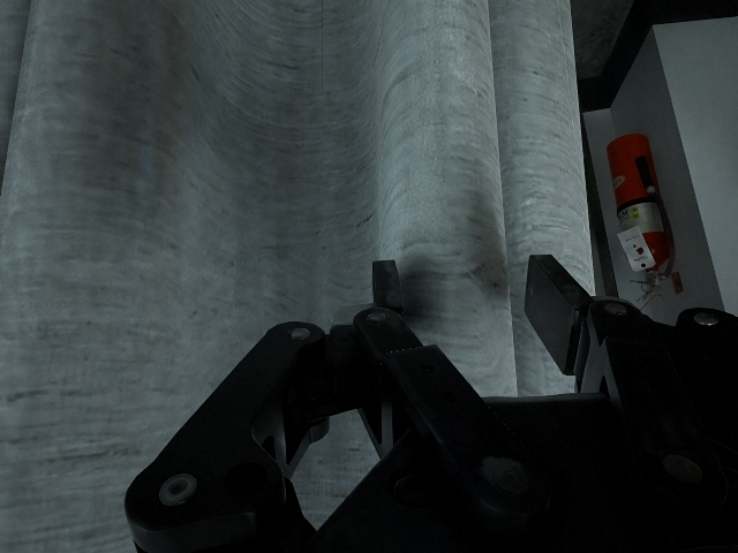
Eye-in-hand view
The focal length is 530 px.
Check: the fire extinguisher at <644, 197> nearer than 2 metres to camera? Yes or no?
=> Yes.
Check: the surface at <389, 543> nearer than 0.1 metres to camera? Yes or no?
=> Yes.
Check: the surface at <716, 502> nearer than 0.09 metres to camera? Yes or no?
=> Yes.
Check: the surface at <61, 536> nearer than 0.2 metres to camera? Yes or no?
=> Yes.
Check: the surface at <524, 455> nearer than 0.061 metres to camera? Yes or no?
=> No.
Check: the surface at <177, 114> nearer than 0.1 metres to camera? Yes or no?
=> No.
